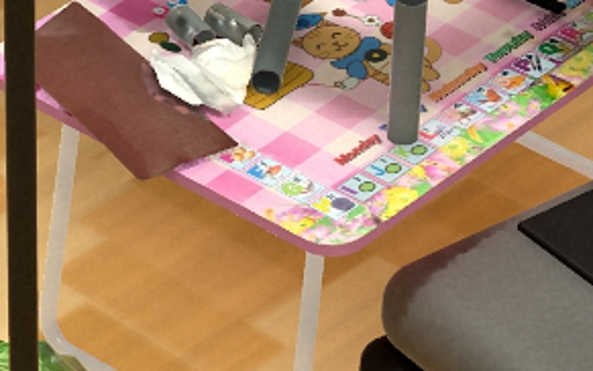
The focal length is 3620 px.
Please estimate how far the white crumpled tissue seen at x=186, y=78 lies from the reddish-brown sheet seen at x=168, y=133. Round it. Spell it out. seven centimetres
depth from camera for the point at x=394, y=280
Round it. Spell it out. three hundred twelve centimetres
In this image, is the white crumpled tissue seen at x=186, y=78 over 600 centimetres away from the camera? no
So how far away from us is the reddish-brown sheet seen at x=168, y=133 in this picture? Round it. Spell it out. three hundred five centimetres
Distance between the point at x=453, y=253 and the point at x=92, y=13 please
Round it. Spell it out. thirty-nine centimetres
What's the straight distance from the point at x=394, y=280 over to the point at x=202, y=125? Round it. Spell it out. twenty-two centimetres
Can you tell how far the point at x=453, y=253 is from the camera? Round it. Spell it out. three hundred thirteen centimetres
How far does the point at x=589, y=239 sit from the point at x=428, y=357? Round it. Spell it out. eighteen centimetres
